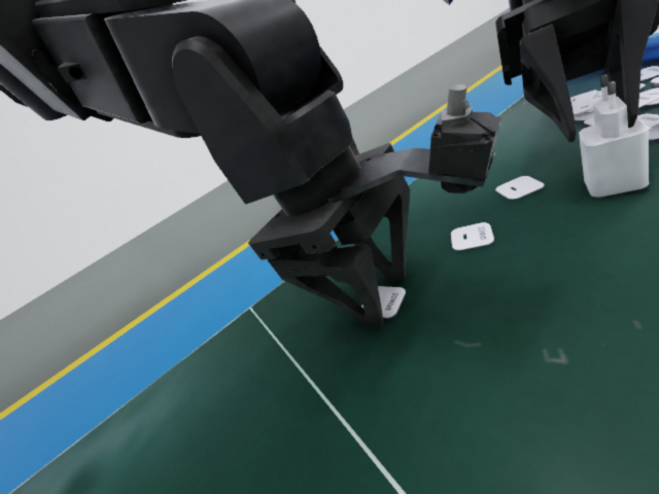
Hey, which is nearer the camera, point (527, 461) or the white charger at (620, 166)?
Should be point (527, 461).
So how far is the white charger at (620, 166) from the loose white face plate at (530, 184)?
That's roughly 6.8 centimeters.
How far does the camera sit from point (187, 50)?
I'd say 14.2 centimeters.
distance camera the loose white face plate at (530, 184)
The depth is 28.8 centimeters.
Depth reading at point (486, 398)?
The depth is 16.3 centimeters.
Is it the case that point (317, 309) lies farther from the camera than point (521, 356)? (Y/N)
Y.
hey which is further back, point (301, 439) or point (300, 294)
Probably point (300, 294).
